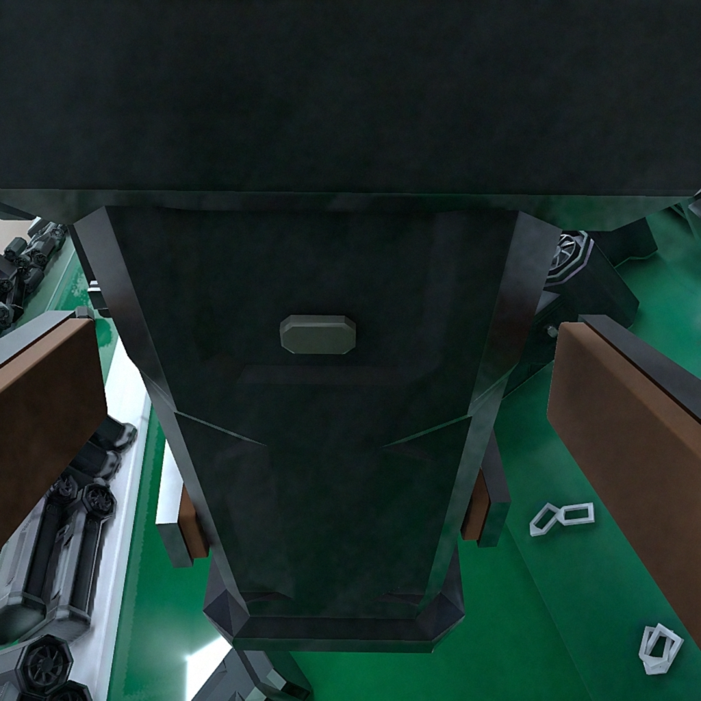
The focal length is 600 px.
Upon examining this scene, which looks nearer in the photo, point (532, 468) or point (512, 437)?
point (532, 468)

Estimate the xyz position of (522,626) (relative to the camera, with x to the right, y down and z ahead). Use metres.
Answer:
(0.088, 0.142, 0.309)

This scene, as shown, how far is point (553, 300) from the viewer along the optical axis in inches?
13.22

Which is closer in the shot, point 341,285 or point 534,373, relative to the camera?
point 341,285

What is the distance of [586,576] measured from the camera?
287 mm

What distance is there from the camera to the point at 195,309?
6.3 centimetres

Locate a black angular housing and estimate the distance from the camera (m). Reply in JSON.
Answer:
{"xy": [16, 293], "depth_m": 1.595}

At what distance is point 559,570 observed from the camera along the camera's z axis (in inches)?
11.66

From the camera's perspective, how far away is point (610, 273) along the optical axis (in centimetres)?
33.6

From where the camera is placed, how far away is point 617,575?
0.913 feet

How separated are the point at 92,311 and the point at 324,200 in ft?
4.027

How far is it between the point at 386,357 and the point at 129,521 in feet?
1.985

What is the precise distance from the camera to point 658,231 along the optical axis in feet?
1.292

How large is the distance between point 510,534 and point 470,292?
0.316 meters

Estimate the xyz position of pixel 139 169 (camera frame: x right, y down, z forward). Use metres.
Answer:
(-0.016, -0.014, 0.045)

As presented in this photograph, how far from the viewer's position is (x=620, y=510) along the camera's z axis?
0.064 meters

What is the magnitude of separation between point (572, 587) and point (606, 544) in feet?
0.086

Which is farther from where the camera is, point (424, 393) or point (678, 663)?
point (678, 663)
